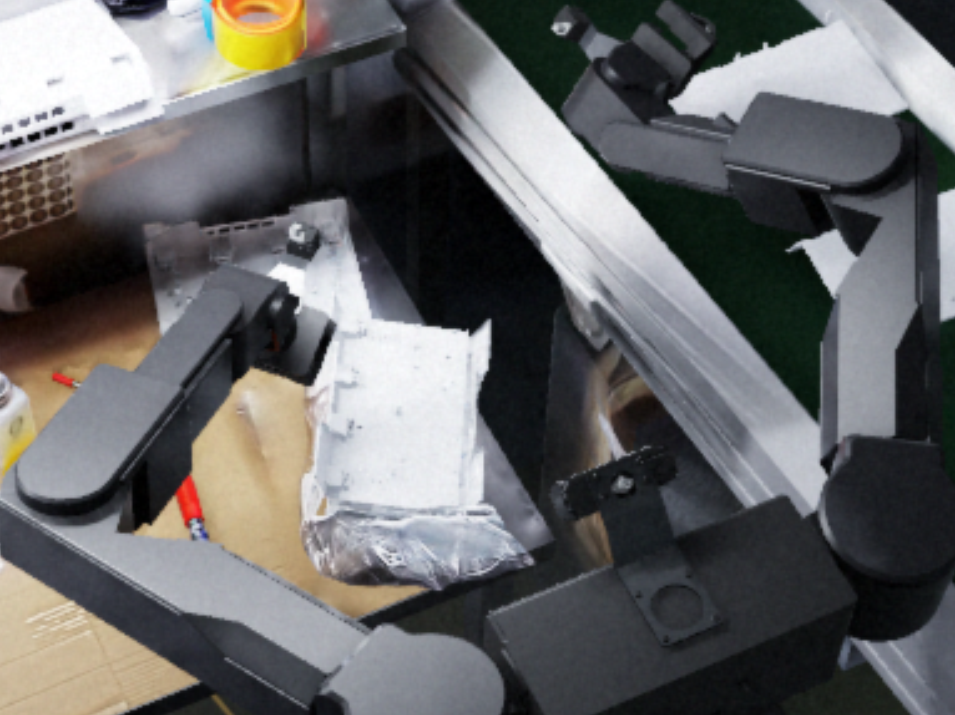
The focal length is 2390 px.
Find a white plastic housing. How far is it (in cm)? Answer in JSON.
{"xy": [387, 402], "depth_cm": 246.5}
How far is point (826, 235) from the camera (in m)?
2.313
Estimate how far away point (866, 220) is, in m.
2.052
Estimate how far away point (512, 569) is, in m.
2.394
